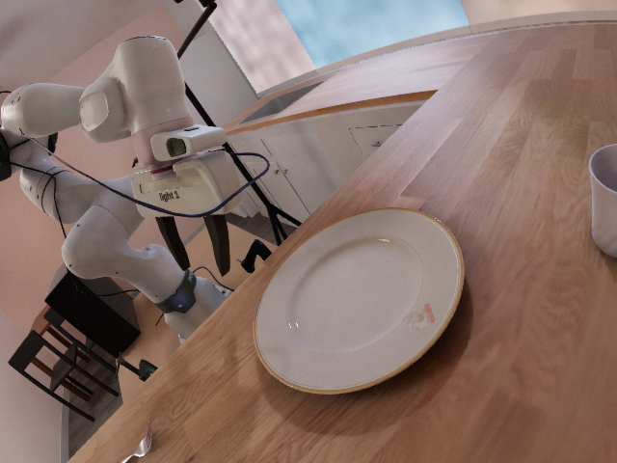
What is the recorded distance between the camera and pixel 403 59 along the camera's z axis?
1.178 m

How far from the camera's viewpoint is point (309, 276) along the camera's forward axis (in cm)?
41.1

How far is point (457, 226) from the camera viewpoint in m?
0.353

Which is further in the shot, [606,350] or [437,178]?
[437,178]

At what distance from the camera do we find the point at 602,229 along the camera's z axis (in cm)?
20.0

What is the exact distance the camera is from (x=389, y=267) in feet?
1.156

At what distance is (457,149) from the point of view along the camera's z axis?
0.473 metres

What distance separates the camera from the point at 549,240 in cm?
26.2

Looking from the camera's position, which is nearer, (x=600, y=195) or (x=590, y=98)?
(x=600, y=195)

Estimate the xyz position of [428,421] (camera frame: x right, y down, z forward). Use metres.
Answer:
(0.097, 0.154, 0.209)

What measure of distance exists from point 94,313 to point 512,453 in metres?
0.977

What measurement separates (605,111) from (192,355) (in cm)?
77.8

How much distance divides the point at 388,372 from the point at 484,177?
11.90 inches

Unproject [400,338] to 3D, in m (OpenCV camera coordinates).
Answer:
(0.083, 0.097, 0.265)

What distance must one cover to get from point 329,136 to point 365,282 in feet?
3.137

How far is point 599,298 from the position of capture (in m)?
0.188

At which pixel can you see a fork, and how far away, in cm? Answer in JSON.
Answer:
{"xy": [147, 440], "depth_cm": 32.2}

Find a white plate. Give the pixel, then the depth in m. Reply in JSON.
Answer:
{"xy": [411, 284], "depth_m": 0.317}
